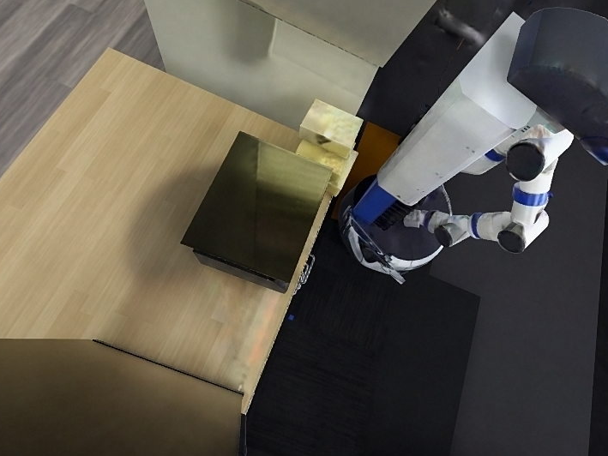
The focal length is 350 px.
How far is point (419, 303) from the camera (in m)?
2.001
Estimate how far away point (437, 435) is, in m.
1.807
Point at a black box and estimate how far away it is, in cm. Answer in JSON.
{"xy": [256, 210], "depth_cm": 87.5}
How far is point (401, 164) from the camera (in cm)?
108.0
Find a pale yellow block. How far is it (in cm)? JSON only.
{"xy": [324, 117], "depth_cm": 102.6}
